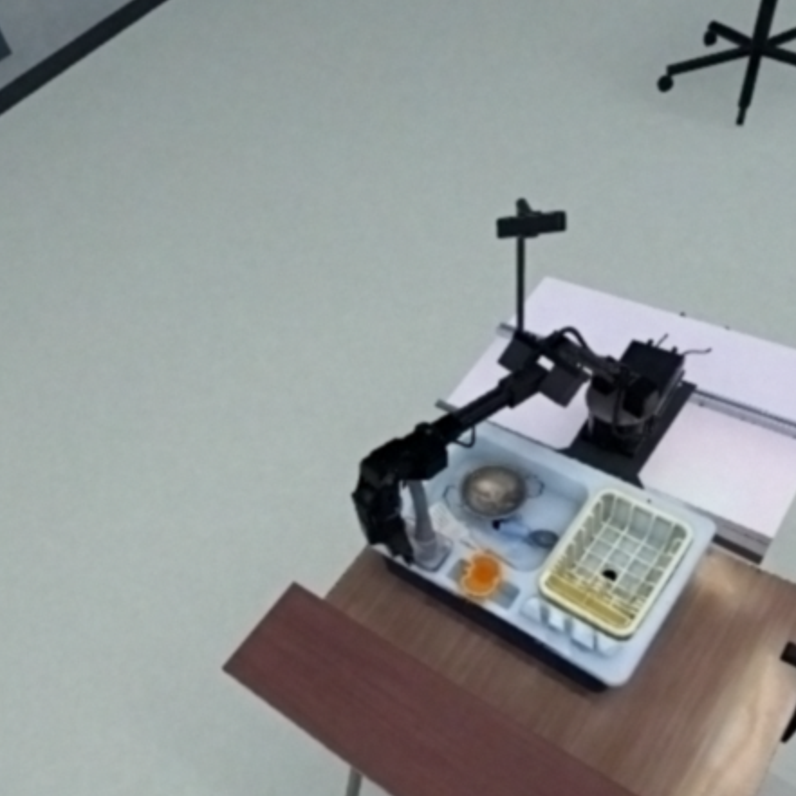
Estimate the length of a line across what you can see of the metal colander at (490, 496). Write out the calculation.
Actual span ≈ 8.8 cm
Edges: (483, 517), (503, 464)
Span in the image = sqrt((503 - 483)^2 + (517 - 464)^2) = 57 px
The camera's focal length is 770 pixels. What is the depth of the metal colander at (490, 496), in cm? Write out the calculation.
Distance from the camera = focal length * actual span / span in the image = 770 * 8.8 / 57 = 118.9 cm
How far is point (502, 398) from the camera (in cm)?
91.9
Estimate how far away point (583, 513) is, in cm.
103.9
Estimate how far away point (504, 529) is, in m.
1.107
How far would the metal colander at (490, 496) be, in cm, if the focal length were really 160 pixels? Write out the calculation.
Distance from the camera = focal length * actual span / span in the image = 160 * 8.8 / 57 = 24.7 cm
